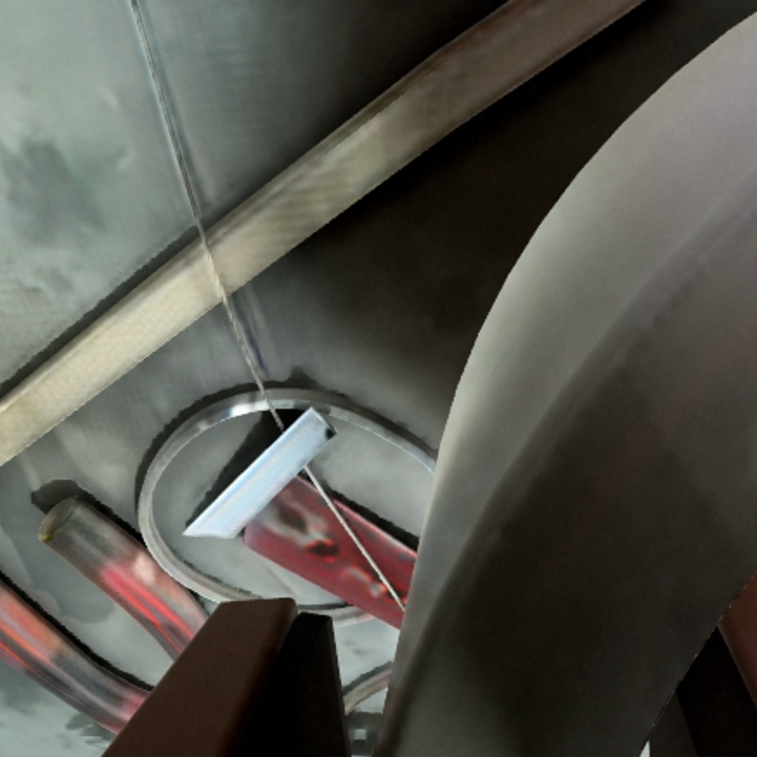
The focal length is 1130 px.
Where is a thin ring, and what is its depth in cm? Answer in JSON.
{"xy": [210, 588], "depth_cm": 35.0}
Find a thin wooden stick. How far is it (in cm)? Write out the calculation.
Pixel: (496, 66)
Edges: (391, 86), (432, 145)
Span in the image = sqrt((432 - 391)^2 + (145 - 86)^2) = 72 px
Physical span: about 1.5 cm
Depth = focal length * physical span / span in the image = 1130 * 1.5 / 72 = 23.5 cm
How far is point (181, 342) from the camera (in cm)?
29.2
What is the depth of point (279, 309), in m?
0.286
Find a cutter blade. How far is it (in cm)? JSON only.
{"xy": [224, 522], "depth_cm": 33.0}
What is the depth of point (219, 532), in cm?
33.4
